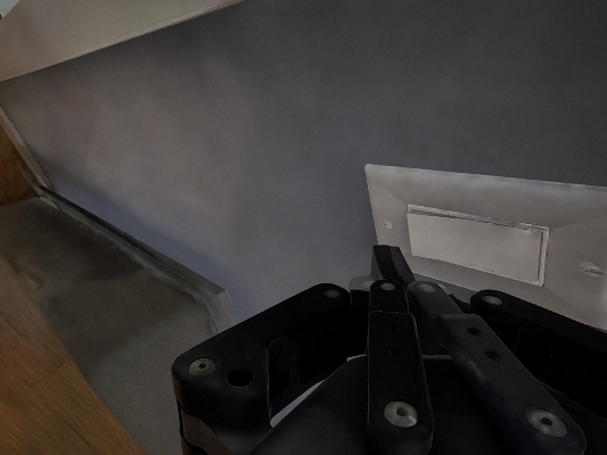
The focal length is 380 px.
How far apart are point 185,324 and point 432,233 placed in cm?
30.4

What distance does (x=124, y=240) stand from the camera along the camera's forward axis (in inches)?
22.69

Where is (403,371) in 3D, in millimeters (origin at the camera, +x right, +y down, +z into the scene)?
(21, 30, 80)

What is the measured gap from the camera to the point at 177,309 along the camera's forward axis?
0.413 meters

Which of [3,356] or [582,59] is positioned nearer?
[582,59]

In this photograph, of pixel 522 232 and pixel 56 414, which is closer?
pixel 522 232

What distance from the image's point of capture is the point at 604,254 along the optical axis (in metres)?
0.155

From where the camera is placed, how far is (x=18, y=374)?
1084mm

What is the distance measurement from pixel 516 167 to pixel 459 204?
30 millimetres

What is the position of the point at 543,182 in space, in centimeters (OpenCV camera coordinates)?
(10.0, -1.9, 15.9)

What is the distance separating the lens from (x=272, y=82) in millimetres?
234

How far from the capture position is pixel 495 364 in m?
0.082

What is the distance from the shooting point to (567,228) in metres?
0.158

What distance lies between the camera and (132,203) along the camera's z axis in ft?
1.874

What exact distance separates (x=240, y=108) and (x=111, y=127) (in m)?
0.275

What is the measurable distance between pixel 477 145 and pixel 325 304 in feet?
0.359

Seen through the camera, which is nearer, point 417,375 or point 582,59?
point 417,375

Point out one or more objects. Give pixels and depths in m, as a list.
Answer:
- light switch [427,232]: 0.204 m
- grey rectangular slab [96,316]: 0.427 m
